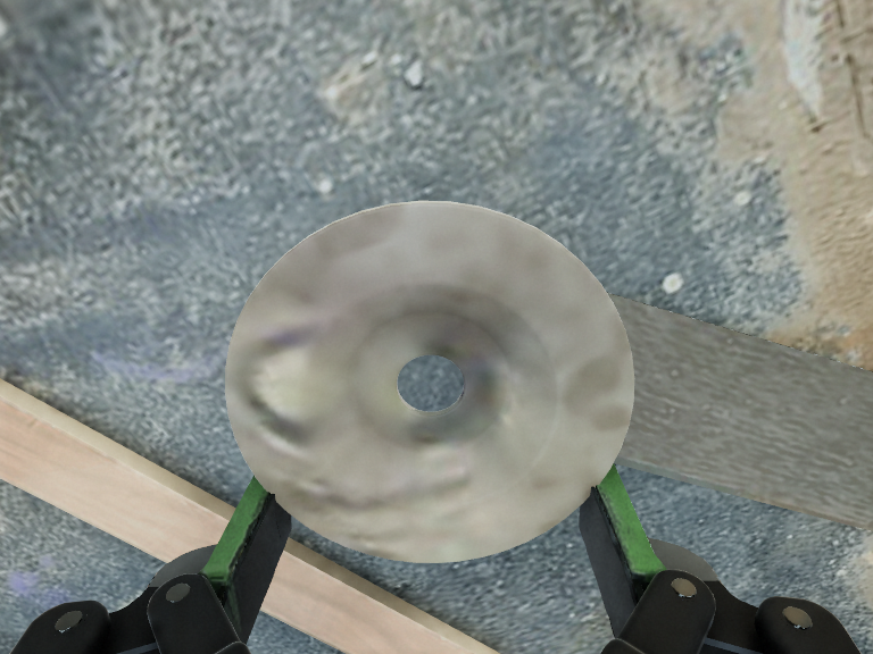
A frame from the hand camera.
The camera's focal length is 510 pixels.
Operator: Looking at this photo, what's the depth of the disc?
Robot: 0.125 m
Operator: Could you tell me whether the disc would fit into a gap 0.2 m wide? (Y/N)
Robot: Y
